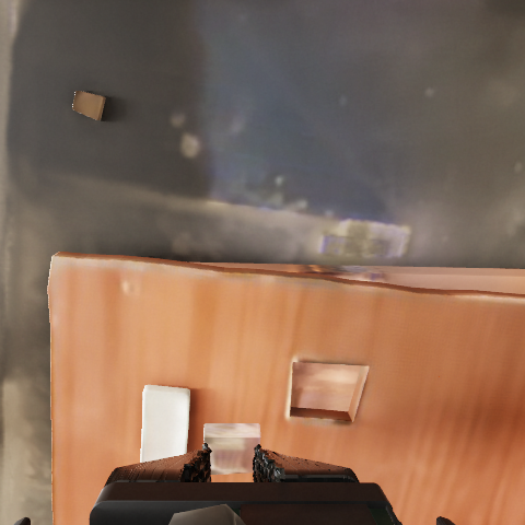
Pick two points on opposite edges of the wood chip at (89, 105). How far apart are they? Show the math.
True size ≈ 1.3 cm
Opposite edges: (73, 101), (102, 108)
Size in pixels = √((102 − 73)² + (108 − 101)²) = 30 px
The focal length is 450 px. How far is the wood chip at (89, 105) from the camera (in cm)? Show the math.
Distance = focal length × true size ÷ size in pixels = 450 × 1.3 ÷ 30 = 19.5 cm
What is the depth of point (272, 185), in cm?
22.0
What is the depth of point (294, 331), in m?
0.21
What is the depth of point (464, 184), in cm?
22.3
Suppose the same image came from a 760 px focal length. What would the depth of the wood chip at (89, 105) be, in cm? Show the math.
Distance = focal length × true size ÷ size in pixels = 760 × 1.3 ÷ 30 = 32.9 cm
